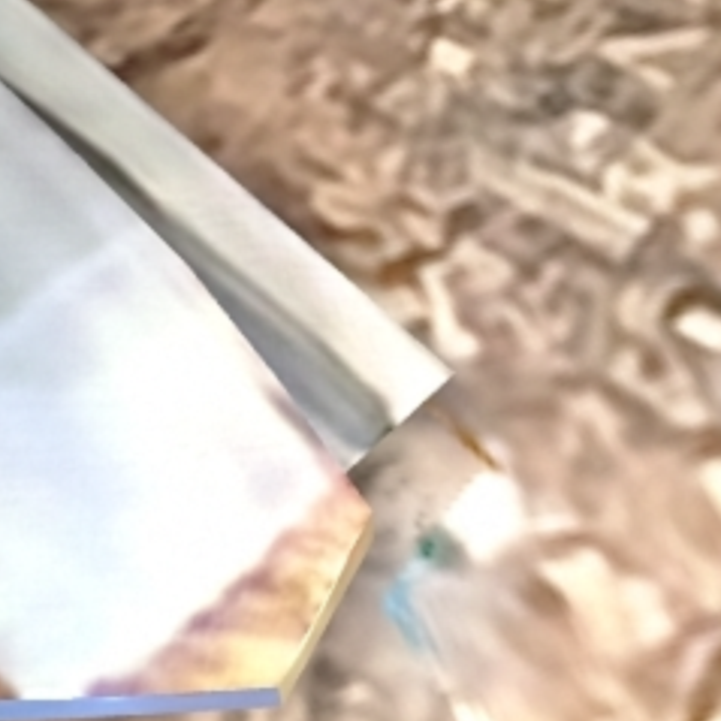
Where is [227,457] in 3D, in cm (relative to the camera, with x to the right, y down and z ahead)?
(-4.5, 3.3, 171.8)

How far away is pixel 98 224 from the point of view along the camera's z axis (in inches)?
69.44

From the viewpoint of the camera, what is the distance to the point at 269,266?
5.876ft

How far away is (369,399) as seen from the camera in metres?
1.765

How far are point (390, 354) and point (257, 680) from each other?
15.4cm

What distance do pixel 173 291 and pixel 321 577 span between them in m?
0.123

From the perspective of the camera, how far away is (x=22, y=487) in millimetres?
1709

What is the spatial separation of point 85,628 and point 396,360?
0.166m

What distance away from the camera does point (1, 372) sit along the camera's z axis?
1.732 m

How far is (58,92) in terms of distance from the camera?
1.823 m

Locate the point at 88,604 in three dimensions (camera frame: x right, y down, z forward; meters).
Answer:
(-0.091, 0.082, 1.687)

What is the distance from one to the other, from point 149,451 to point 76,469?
2.6cm

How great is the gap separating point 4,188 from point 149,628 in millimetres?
181

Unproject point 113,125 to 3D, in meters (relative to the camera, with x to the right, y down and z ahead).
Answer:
(-0.089, -0.085, 1.817)

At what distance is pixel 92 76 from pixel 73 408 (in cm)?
15.6

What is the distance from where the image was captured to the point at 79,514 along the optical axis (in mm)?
1705

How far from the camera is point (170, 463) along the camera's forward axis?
1716mm

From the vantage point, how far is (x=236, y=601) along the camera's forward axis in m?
1.691
